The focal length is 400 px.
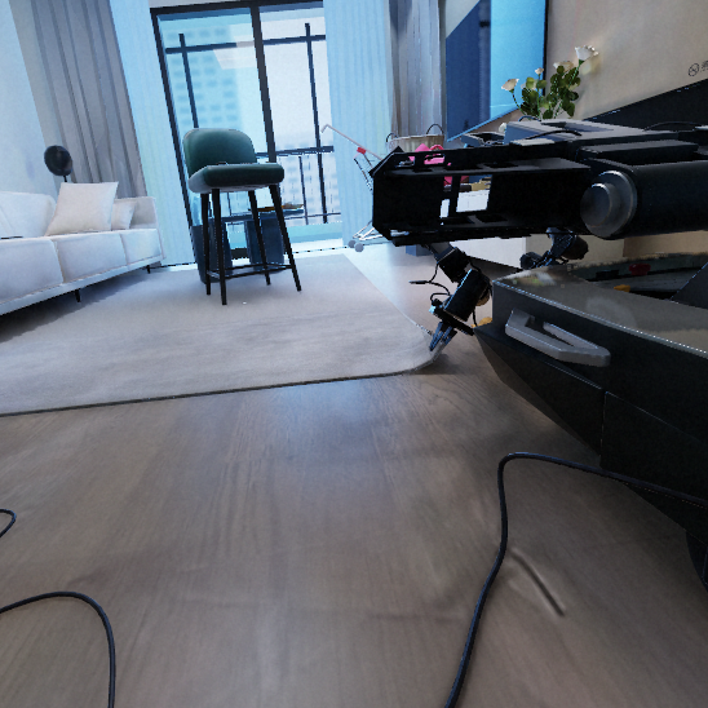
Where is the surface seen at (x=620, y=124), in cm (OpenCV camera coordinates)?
(97.0, -86.2, 150.6)

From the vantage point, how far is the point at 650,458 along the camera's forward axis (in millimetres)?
409

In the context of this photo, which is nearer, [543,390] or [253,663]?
[253,663]

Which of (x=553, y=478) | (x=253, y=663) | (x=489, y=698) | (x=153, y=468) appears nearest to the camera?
(x=489, y=698)

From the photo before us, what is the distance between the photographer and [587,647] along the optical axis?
1.277 ft

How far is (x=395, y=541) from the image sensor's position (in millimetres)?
500

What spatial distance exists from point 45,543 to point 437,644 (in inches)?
19.33

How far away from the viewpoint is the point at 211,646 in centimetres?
39.1

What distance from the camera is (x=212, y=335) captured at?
1.350m

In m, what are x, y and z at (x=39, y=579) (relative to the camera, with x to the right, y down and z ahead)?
(-0.372, 0.260, 0.462)

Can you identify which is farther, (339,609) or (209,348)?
(209,348)

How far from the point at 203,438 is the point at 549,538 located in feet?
1.819

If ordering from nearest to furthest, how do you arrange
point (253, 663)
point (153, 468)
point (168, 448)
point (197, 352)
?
point (253, 663) → point (153, 468) → point (168, 448) → point (197, 352)

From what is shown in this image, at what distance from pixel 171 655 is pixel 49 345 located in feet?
4.645

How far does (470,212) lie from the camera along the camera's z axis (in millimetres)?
689

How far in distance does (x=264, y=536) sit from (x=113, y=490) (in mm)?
277

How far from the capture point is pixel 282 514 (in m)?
0.547

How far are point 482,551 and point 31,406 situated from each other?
3.268 feet

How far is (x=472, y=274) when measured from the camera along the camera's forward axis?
37.05 inches

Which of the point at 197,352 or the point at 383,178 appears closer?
the point at 383,178

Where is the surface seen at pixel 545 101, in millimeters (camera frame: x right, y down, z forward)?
(808, -1099, 1709)

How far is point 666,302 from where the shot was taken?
455 millimetres

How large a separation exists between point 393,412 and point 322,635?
42.9 centimetres
